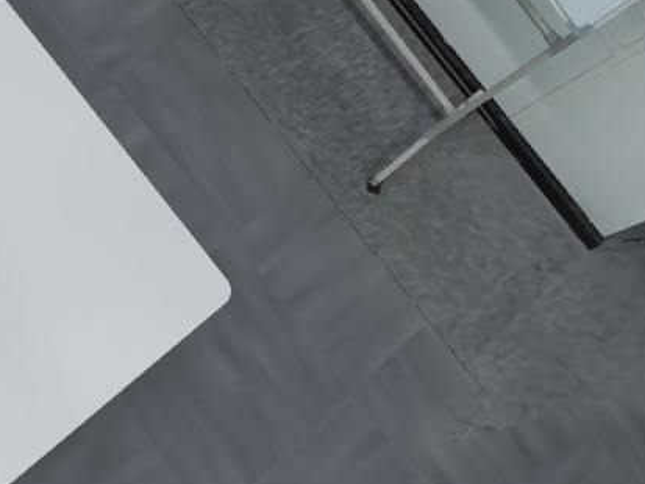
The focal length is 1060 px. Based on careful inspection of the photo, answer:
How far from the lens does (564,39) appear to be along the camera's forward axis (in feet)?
7.81

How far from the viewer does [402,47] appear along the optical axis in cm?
279.7

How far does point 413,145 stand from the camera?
2912 millimetres

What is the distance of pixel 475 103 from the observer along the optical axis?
270.9cm
